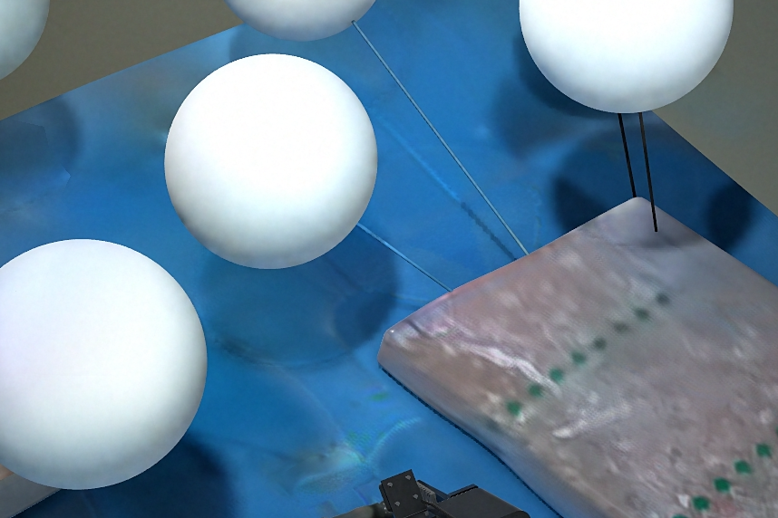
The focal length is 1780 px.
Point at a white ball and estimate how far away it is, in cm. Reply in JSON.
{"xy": [99, 422], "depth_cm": 134.7}
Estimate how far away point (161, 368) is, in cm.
136.8
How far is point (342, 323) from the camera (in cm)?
184.5
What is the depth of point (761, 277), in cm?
183.0
